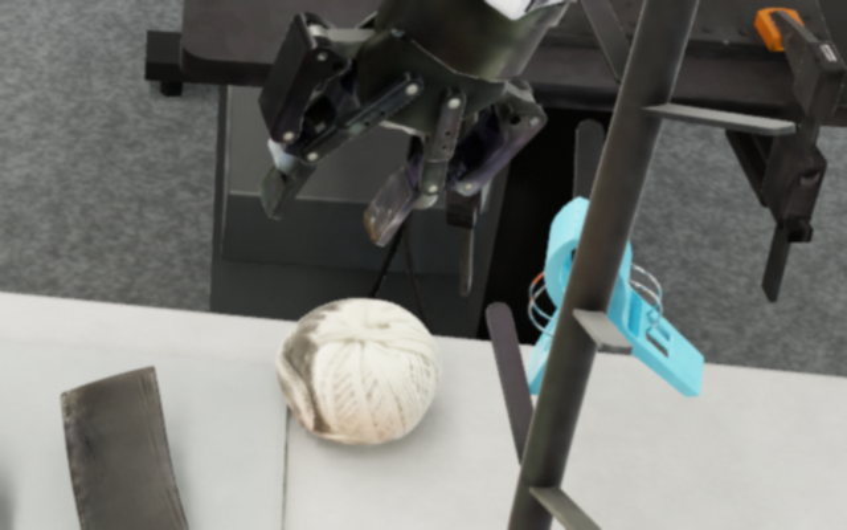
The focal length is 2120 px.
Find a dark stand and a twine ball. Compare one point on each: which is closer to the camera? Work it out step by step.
Dark stand: pixel (658, 62), depth ≈ 78.2 cm
Twine ball: pixel (372, 394), depth ≈ 113.7 cm
Compare the depths: 78.2 < 113.7
Closer to the camera: dark stand
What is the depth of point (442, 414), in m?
1.209
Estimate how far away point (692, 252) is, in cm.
255.1
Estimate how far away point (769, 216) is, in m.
2.624
